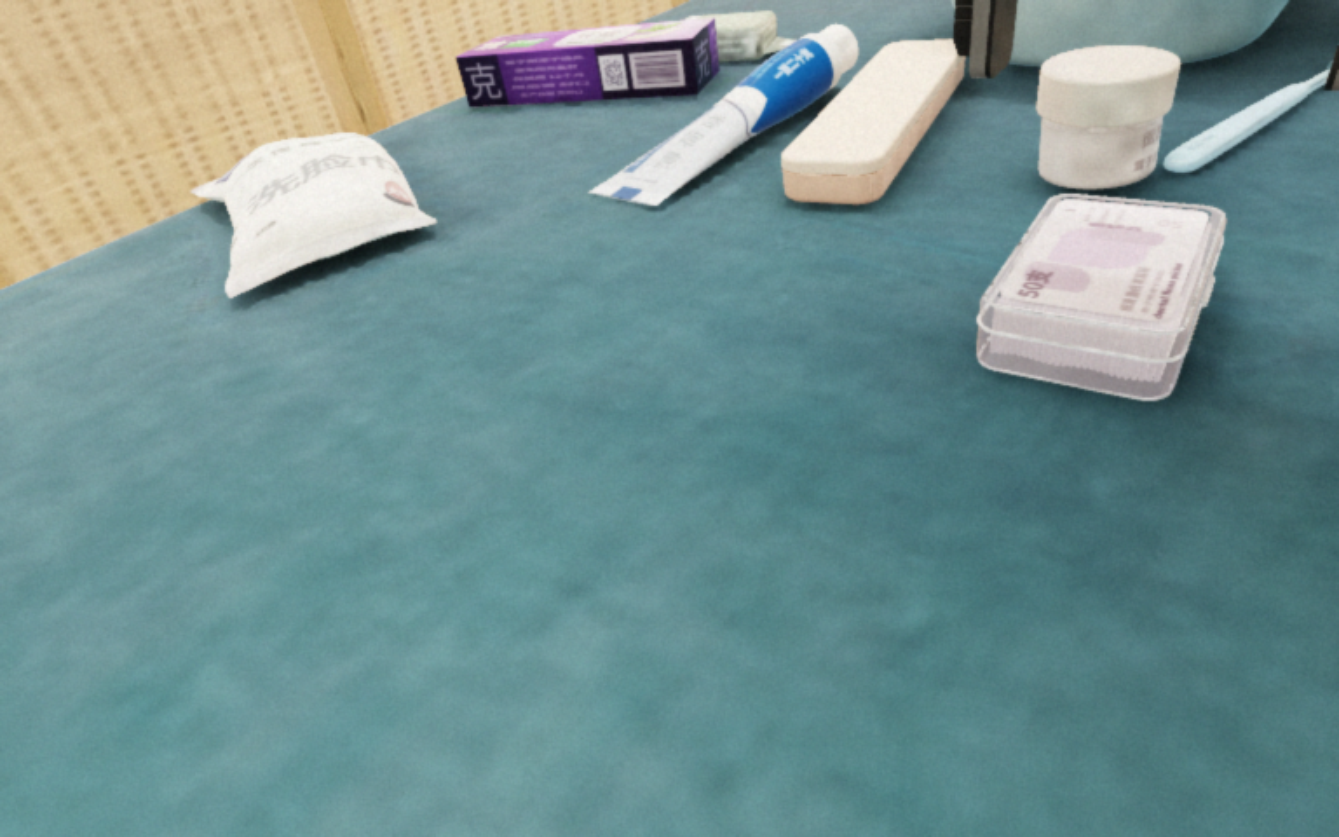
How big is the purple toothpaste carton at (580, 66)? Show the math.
Physical size ≈ 19.6 cm
Edge pixels: (460, 76), (718, 55)
Apparent size = √((718 − 460)² + (76 − 55)²) = 259 px
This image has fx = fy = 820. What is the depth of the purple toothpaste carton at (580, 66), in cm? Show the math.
Depth = focal length × physical size ÷ apparent size = 820 × 19.6 ÷ 259 = 62.1 cm
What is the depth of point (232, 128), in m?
1.076
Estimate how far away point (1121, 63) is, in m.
0.351
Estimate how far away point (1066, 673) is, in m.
0.183
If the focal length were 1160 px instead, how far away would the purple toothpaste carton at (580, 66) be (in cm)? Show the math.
Depth = focal length × physical size ÷ apparent size = 1160 × 19.6 ÷ 259 = 87.8 cm
